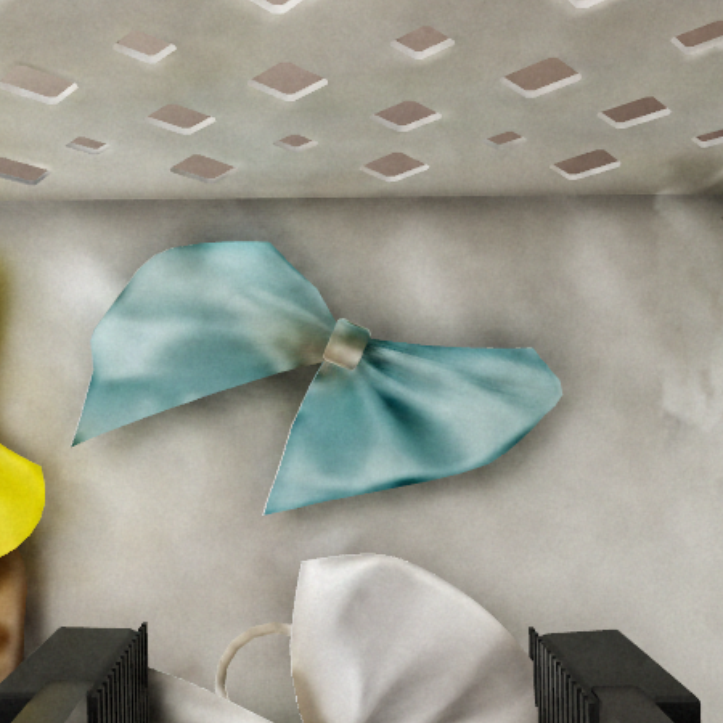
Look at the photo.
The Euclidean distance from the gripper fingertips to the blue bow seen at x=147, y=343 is five centimetres.
